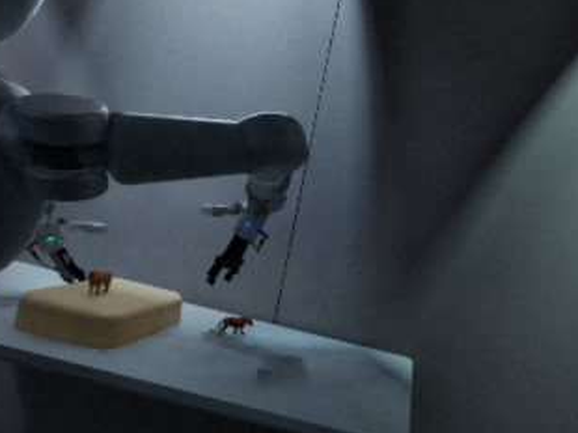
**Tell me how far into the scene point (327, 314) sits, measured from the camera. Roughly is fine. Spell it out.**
one hundred forty-seven centimetres

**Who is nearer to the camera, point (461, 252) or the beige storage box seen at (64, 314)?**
the beige storage box seen at (64, 314)

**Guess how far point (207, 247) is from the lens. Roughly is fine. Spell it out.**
one hundred fifty-nine centimetres

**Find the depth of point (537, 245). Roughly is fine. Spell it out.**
one hundred twenty-eight centimetres

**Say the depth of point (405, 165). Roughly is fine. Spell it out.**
one hundred forty-one centimetres

